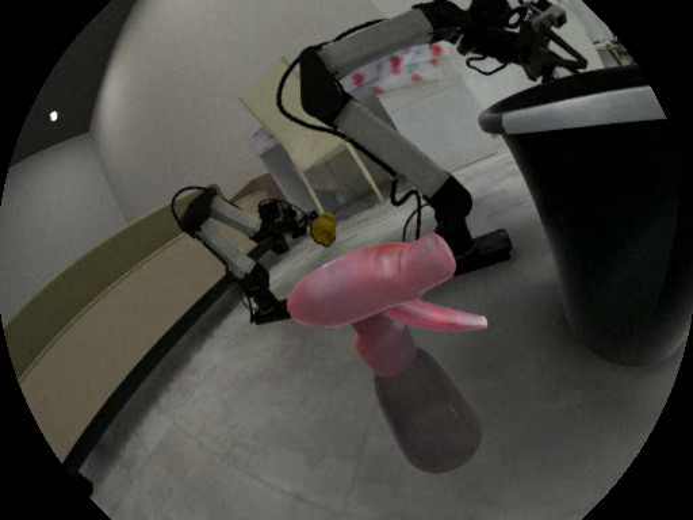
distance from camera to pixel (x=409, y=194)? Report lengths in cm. 42.2
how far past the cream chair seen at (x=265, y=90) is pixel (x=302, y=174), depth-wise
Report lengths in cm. 32.2
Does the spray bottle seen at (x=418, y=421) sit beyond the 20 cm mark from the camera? Nope
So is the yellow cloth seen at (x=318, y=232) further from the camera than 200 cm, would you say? Nope
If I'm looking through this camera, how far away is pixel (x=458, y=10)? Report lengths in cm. 19.2
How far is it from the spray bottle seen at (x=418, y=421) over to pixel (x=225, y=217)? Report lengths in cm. 69.2
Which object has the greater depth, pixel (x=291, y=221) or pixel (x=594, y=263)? pixel (x=291, y=221)
